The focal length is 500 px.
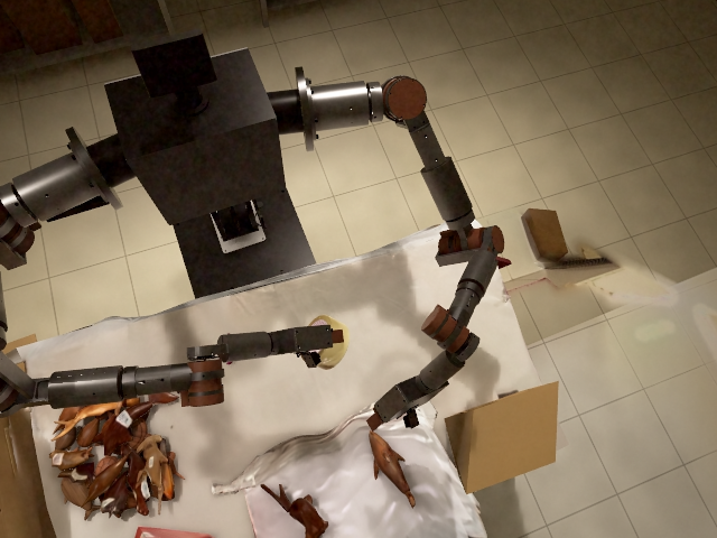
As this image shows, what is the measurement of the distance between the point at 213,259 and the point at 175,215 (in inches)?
31.57

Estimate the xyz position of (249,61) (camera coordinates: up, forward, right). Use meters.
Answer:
(0.413, 0.998, -0.217)

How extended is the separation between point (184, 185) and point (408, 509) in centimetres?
91.1

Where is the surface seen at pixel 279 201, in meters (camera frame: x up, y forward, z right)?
(0.273, 2.021, -0.318)

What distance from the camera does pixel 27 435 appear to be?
4.598ft

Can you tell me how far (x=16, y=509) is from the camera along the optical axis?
3.881 feet

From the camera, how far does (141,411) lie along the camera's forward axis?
1255 millimetres

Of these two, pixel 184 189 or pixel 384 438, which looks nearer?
pixel 184 189

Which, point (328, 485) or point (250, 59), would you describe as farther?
point (328, 485)

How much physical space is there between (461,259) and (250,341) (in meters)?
0.526

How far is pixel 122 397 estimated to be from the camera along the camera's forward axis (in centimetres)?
82.3

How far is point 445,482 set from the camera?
1.249m

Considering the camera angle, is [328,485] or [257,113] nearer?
[257,113]

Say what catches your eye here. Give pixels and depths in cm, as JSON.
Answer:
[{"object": "brown cardboard box", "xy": [492, 426], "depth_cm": 104.7}, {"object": "carved brown fish", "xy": [105, 480], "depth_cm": 119.3}, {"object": "carved reddish-brown animal", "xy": [132, 472], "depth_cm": 120.9}, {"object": "brown wooden shark figurine", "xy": [389, 470], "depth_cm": 120.1}]

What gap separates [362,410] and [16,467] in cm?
87.9

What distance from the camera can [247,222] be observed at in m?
1.917

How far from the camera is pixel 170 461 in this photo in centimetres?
124.9

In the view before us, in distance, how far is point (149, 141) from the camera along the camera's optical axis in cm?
91.9
